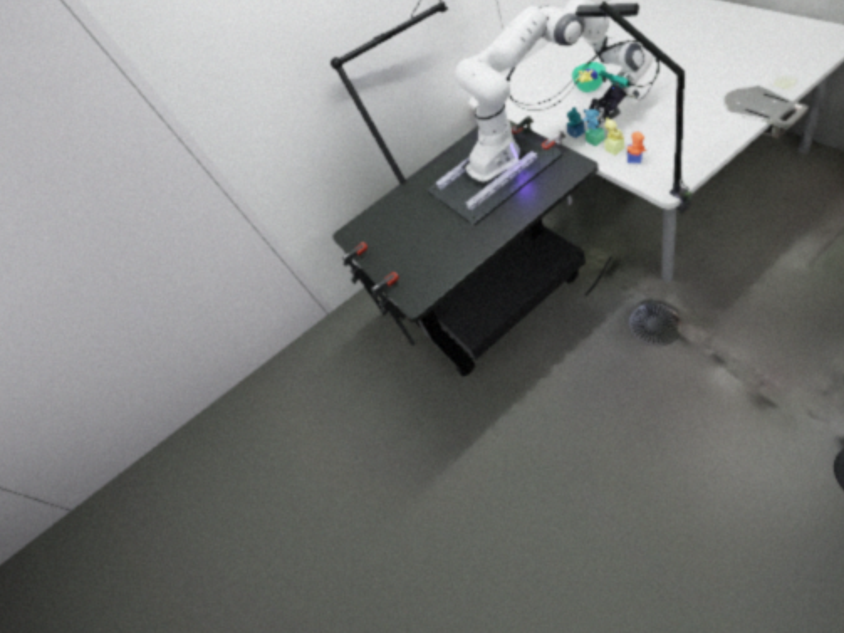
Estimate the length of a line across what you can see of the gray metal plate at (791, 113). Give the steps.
True size ≈ 28.1 cm
Edges: (726, 95), (795, 124)
Size in pixels = √((795 − 726)² + (124 − 95)²) = 75 px
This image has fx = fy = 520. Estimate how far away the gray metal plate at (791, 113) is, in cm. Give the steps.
Depth = focal length × true size / size in pixels = 520 × 28.1 / 75 = 194.8 cm
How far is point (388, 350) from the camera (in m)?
2.549
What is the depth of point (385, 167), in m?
2.535
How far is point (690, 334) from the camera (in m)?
2.157
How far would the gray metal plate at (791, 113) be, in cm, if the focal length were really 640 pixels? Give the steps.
Depth = focal length × true size / size in pixels = 640 × 28.1 / 75 = 239.8 cm
